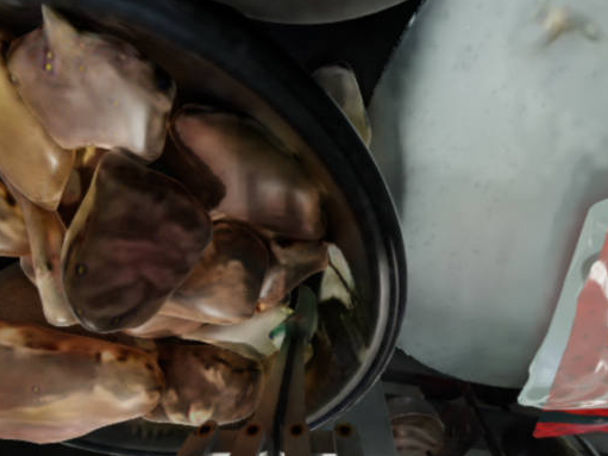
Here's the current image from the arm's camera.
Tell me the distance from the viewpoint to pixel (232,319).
Approximately 5.8 inches.

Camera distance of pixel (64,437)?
Approximately 6.2 inches.

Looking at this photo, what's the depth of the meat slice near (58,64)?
Approximately 3.7 inches.

